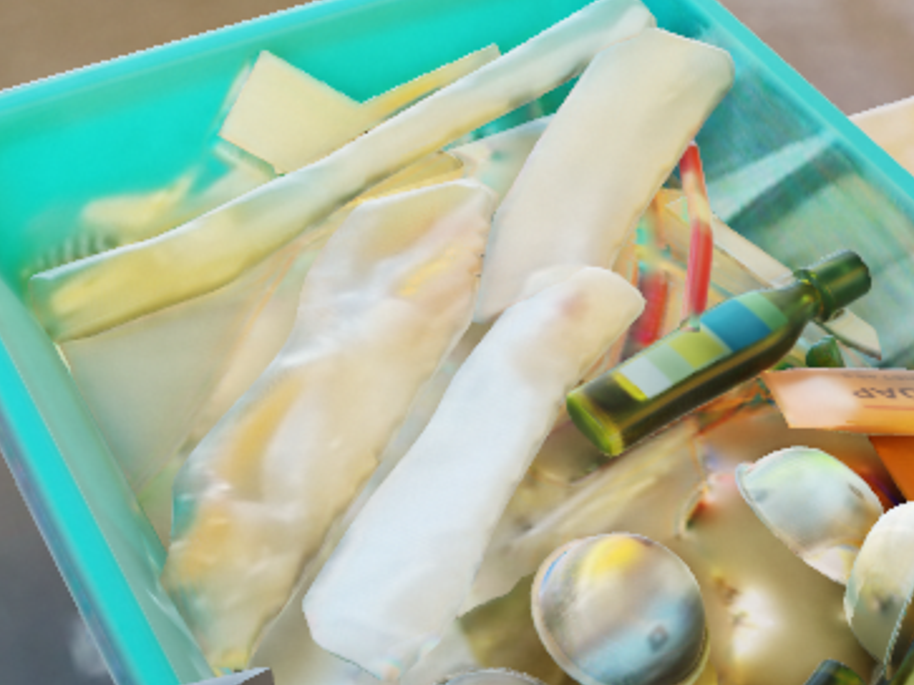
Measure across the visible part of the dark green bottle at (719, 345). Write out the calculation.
True span: about 2.7 cm
Opposite edges: (702, 314), (742, 384)
Span in pixels = sqrt((742 - 702)^2 + (384 - 314)^2) = 81 px
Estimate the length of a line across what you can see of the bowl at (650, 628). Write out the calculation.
True span: about 5.2 cm
Opposite edges: (533, 619), (707, 619)
Span in pixels = 707 - 533 = 174 px
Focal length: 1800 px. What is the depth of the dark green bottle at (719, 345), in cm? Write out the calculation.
Distance from the camera = focal length * true span / span in pixels = 1800 * 2.7 / 81 = 60.0 cm
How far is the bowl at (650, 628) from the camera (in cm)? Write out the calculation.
Distance from the camera = focal length * true span / span in pixels = 1800 * 5.2 / 174 = 53.8 cm
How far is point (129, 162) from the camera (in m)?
0.672
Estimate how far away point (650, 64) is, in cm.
69.3
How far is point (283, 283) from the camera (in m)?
0.673
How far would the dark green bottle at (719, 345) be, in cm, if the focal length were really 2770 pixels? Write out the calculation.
Distance from the camera = focal length * true span / span in pixels = 2770 * 2.7 / 81 = 92.3 cm
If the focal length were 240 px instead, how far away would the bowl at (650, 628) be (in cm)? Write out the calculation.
Distance from the camera = focal length * true span / span in pixels = 240 * 5.2 / 174 = 7.2 cm
